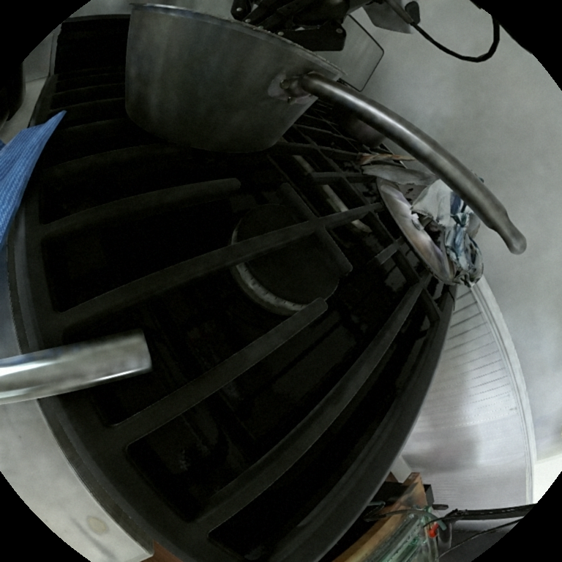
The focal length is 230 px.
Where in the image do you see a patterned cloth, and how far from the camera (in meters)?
(440, 205), 0.231 meters

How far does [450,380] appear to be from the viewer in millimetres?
709

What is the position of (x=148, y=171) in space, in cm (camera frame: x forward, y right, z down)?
(19.8, -13.8, -11.4)

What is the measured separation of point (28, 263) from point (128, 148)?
100 millimetres

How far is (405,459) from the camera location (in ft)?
3.226

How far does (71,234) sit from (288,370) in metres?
0.174

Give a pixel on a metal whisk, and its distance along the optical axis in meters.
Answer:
(113, 365), 0.058 meters

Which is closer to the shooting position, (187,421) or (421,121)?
(187,421)

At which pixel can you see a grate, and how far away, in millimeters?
(36,241), 67 millimeters

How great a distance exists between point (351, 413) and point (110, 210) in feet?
0.679

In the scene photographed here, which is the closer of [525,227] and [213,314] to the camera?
[213,314]

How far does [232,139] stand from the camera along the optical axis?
145 millimetres

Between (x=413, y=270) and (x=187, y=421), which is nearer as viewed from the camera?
(x=187, y=421)

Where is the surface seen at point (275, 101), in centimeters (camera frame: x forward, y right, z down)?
(12.2, -0.4, -11.8)

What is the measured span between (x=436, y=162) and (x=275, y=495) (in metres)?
0.200

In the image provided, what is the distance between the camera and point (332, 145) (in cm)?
44.2

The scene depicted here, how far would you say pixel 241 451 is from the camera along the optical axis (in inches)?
4.40

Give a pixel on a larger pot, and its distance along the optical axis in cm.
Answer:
(209, 96), 10.6 cm

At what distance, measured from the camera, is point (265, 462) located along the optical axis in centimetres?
8.4

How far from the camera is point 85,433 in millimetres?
51

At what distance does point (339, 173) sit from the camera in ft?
0.805
